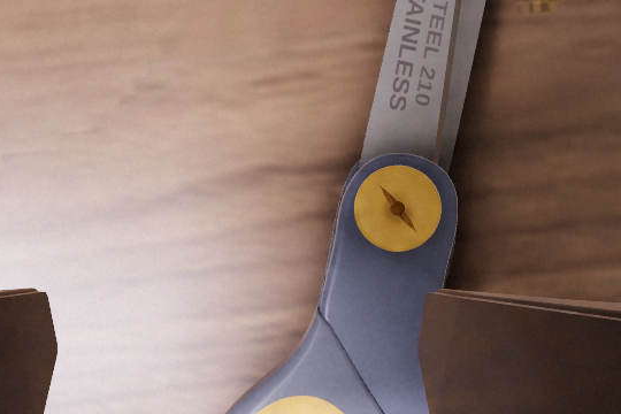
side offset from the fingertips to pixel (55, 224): 3.9cm to the left.
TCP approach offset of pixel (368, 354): 2.8cm.
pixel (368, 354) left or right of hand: Right.
